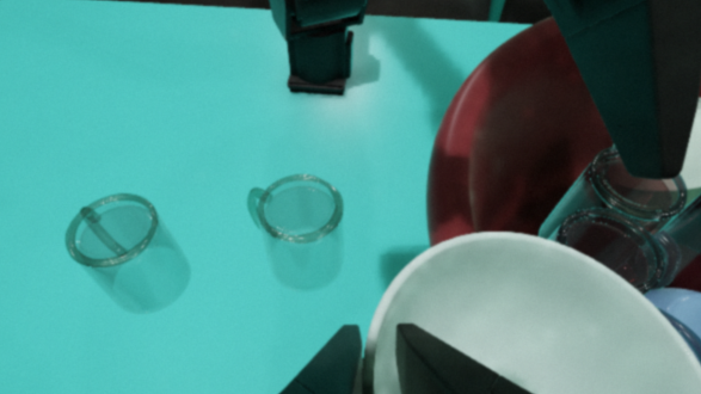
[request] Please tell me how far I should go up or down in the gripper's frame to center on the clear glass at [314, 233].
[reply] Down 1.8 centimetres.
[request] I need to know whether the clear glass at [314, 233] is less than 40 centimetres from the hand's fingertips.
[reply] Yes.
